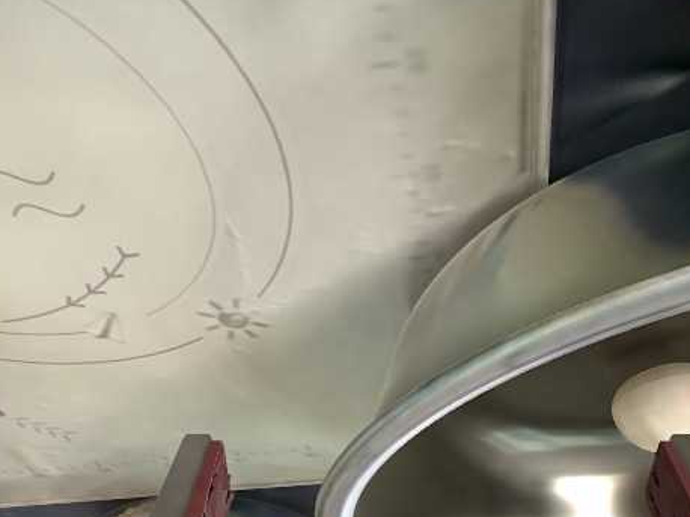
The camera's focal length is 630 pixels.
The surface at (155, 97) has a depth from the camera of 214 mm.
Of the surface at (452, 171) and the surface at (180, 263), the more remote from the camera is the surface at (180, 263).
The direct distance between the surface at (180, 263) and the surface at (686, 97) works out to 213 mm.
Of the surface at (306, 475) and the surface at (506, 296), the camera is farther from the surface at (306, 475).
